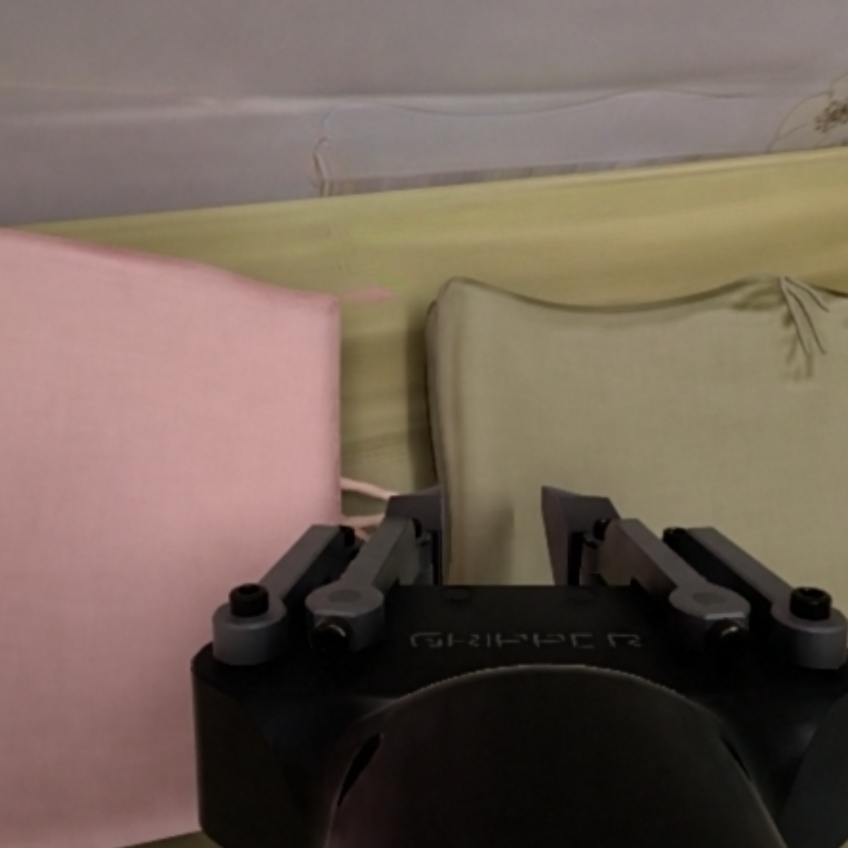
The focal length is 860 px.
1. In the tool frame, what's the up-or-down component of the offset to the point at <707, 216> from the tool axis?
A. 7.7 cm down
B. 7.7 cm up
B.
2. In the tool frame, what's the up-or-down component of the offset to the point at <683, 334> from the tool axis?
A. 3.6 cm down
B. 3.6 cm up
B.
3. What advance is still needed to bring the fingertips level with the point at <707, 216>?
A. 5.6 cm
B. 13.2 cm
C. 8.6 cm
B.
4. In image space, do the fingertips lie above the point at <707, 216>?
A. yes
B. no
B.
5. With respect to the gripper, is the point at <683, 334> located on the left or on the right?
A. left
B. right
B.
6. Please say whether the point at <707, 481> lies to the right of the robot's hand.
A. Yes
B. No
A.
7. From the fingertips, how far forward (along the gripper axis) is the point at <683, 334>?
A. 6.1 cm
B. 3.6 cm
A.
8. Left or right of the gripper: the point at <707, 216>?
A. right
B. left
A.
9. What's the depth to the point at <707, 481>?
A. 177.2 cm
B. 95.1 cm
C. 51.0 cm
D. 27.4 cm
D.
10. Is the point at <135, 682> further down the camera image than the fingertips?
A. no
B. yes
B.
